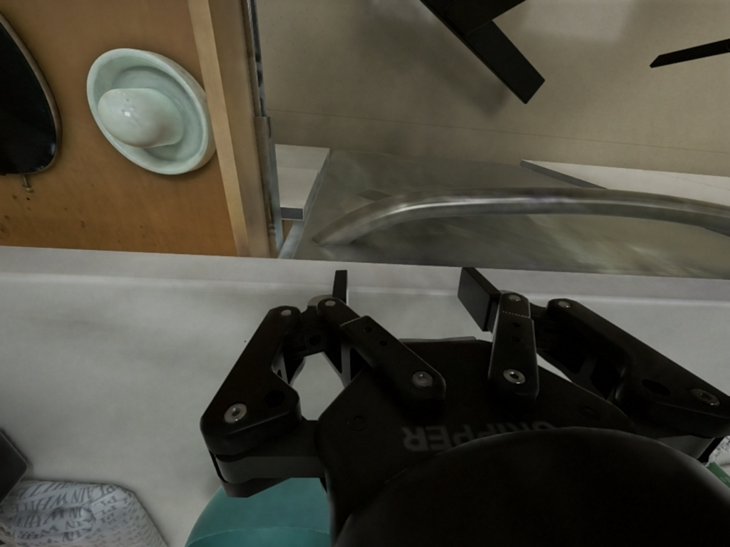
Prompt: When you look at this photo, can you tell me which of the two, the white panel at <721, 181> or the pale round container at <138, 90>, is positioned farther away from the camera that took it?
Response: the white panel

Prompt: When you look at this photo, can you tell me which of the two, the point at <522, 111> or the point at <626, 414>, is positioned farther away from the camera that took it?
Response: the point at <522, 111>

Prompt: When you look at this photo, can you tell me which of the two, the point at <587, 407> or the point at <512, 305>, is positioned farther away from the camera that took it?
Response: the point at <512, 305>

Prompt: When you look at this photo, can you tell me which of the two, the point at <140, 203> or the point at <178, 119>, is positioned farther away from the camera that took it?
Response: the point at <140, 203>

Prompt: Work out how far the point at <198, 328> is from the camera's viewpoint.
Response: 19.4 centimetres

